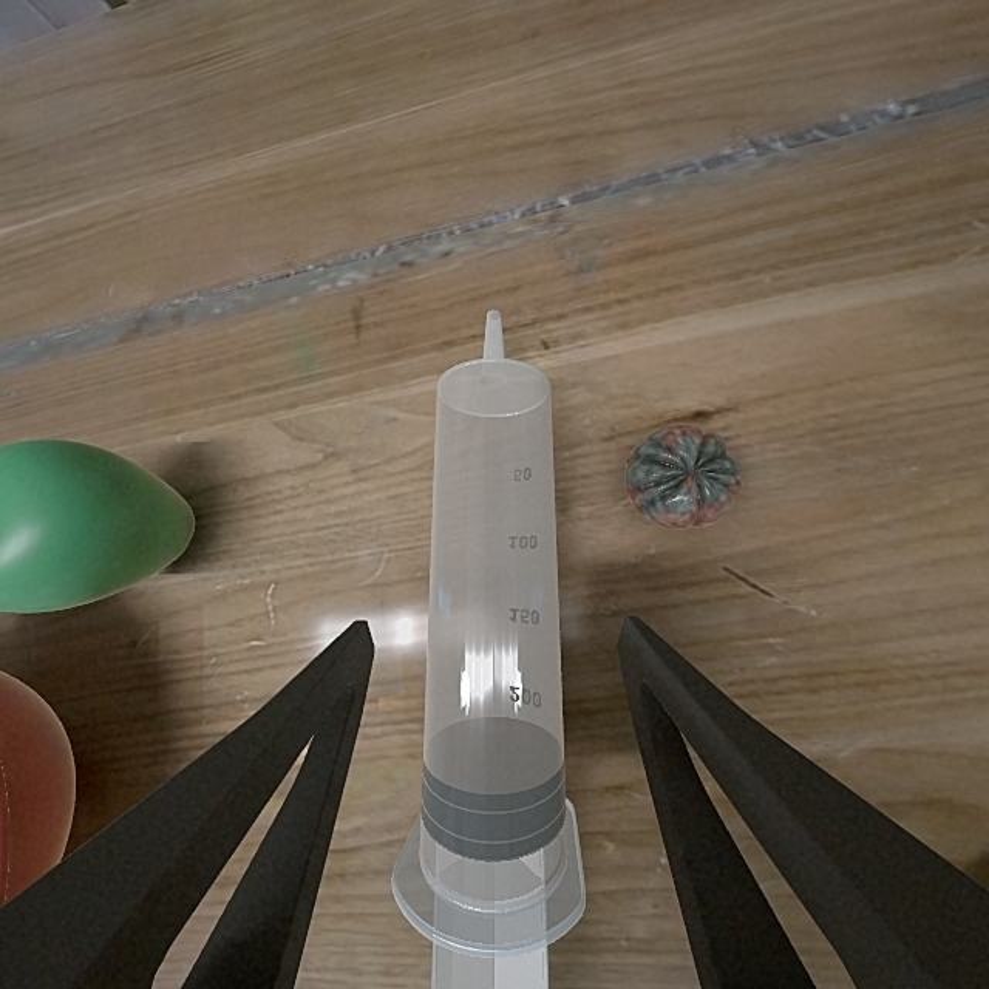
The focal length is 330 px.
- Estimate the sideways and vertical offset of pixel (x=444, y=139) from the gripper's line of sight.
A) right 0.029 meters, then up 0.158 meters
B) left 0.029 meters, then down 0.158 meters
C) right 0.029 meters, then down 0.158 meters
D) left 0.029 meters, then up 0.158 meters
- D
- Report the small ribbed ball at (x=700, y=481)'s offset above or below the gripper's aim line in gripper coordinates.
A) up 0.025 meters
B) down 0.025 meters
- A
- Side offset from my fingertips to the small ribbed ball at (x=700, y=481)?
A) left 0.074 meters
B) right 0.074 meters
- B
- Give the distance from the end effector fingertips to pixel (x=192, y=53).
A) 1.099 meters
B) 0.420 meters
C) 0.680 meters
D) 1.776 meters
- B
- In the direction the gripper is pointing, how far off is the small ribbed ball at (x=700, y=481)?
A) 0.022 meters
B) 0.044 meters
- B
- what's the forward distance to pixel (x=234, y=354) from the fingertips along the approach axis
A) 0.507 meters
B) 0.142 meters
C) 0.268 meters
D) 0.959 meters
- B
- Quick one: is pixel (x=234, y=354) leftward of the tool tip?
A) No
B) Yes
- B
